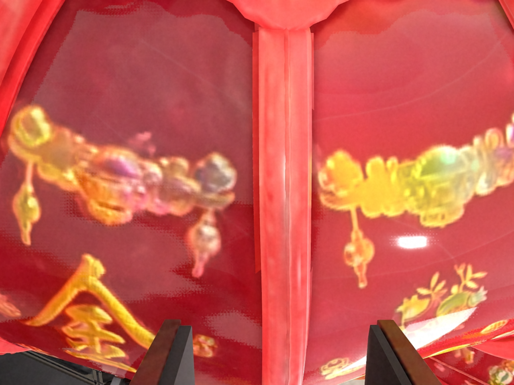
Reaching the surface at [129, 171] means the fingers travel 0.05m left, 0.04m up and 0.04m forward.
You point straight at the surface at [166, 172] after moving 0.04m left and 0.04m up.
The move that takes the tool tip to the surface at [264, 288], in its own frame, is 0.00m left, 0.01m up and 0.02m forward.
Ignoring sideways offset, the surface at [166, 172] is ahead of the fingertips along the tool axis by 0.04m.
